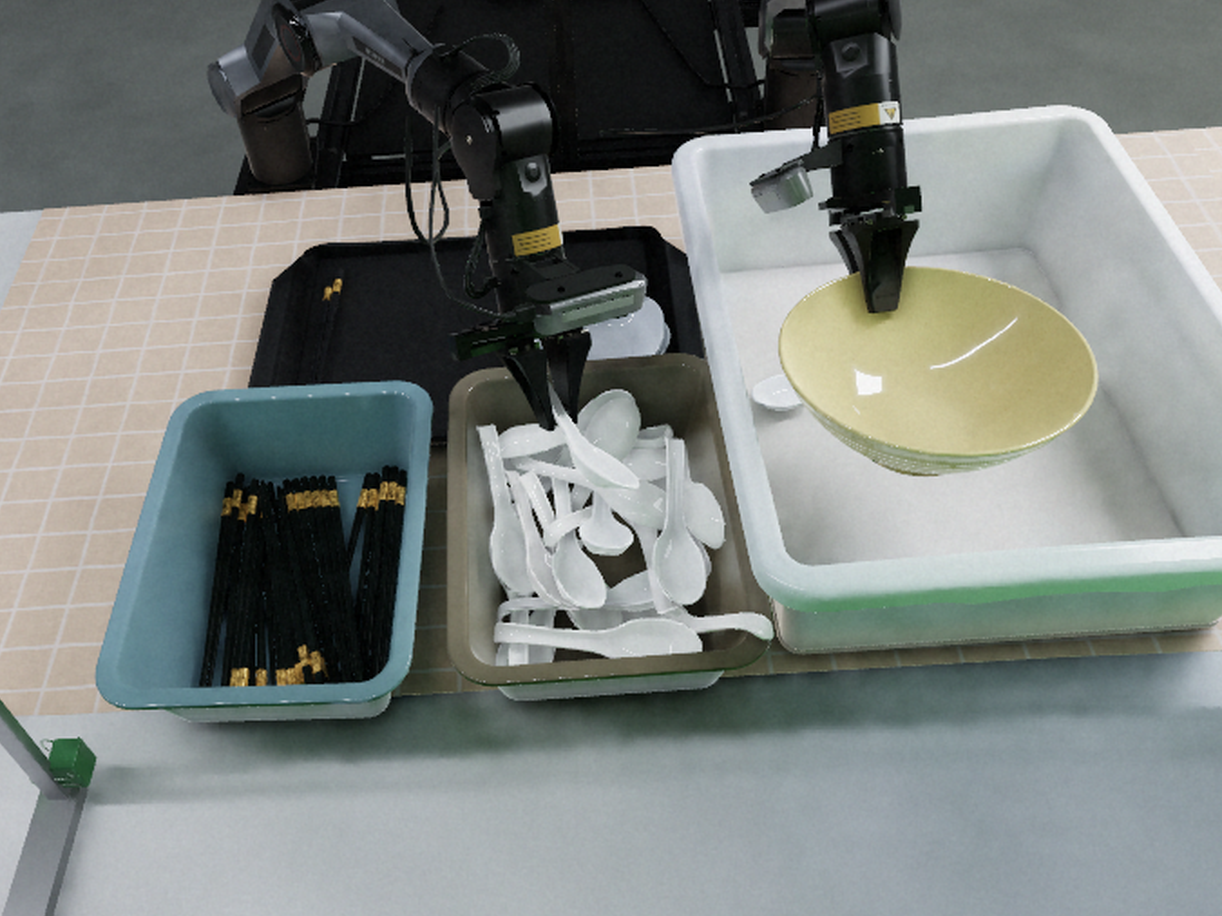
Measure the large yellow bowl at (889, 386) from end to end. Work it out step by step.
True size ≈ 21.6 cm
Opposite edges: (782, 371), (1097, 371)
Size in the image = 1097 - 782 = 315 px
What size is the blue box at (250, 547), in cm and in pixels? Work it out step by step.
True size ≈ 22.9 cm
Opposite edges: (134, 537), (421, 562)
Size in the image = √((421 - 134)² + (562 - 537)²) = 288 px
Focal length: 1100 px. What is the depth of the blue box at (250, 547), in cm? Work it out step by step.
Distance = focal length × true size / size in the image = 1100 × 22.9 / 288 = 87.5 cm
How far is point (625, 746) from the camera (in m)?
0.807
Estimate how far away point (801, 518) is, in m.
0.920
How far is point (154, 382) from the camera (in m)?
1.100
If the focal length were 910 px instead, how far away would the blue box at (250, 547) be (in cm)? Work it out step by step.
Distance = focal length × true size / size in the image = 910 × 22.9 / 288 = 72.4 cm
